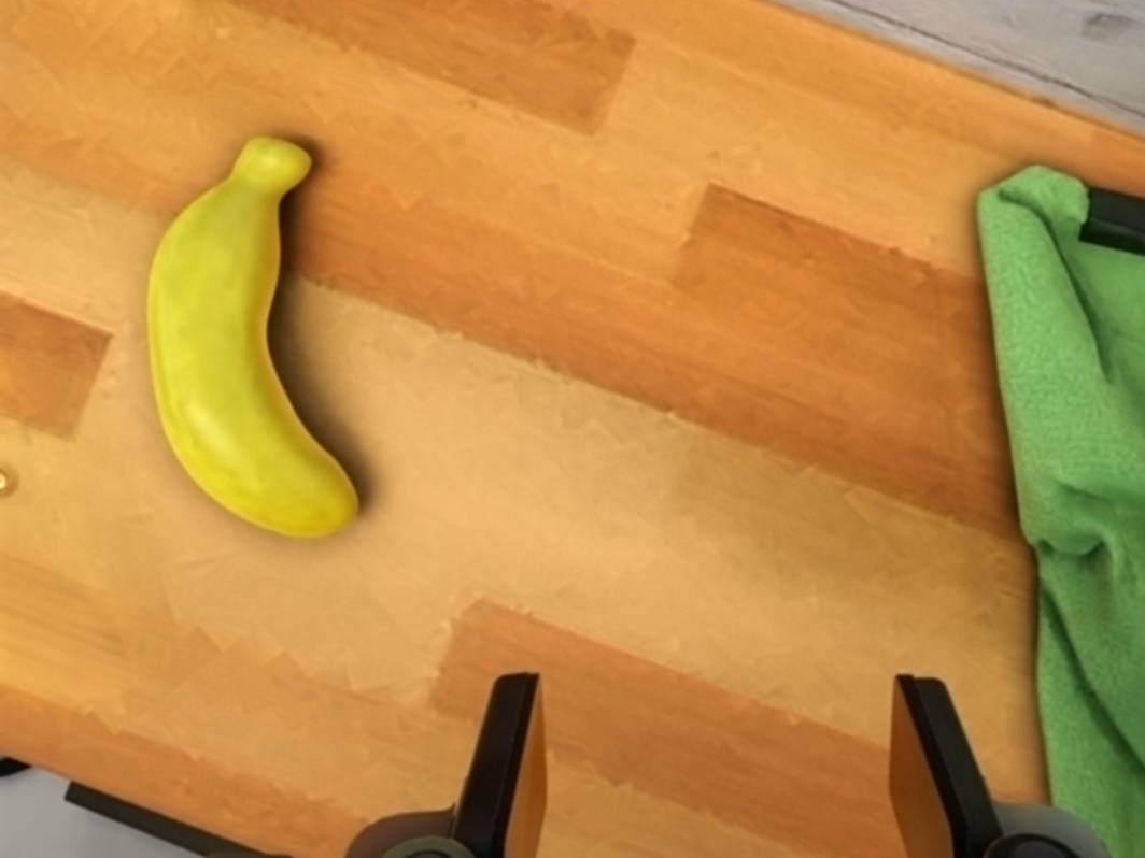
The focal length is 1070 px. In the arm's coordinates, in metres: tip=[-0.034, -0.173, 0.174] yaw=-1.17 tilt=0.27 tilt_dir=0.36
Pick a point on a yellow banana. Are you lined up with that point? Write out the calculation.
Yellow banana: at (218, 420)
Going straight down, the gripper lands at: (702, 586)
Error right in the image ≈ -0.109 m
Error up in the image ≈ 0.043 m
Image right, in the arm's axes = (cos(yaw), sin(yaw)) = (cos(-1.17), sin(-1.17)) = (0.390, -0.921)
Image up, in the arm's axes = (-sin(yaw), cos(yaw)) = (0.921, 0.390)
Move = error right * image right + error up * image up = -0.109 * (0.390, -0.921) + 0.043 * (0.921, 0.390) = (-0.003, 0.117) m
New position = tip + move = (-0.034, -0.173) + (-0.003, 0.117) = (-0.037, -0.056) m
Length of the move = sqrt((-0.003)^2 + 0.117^2) = 0.117 m
Lined up (within 0.02 m)? 0.117 >= 0.02, so no
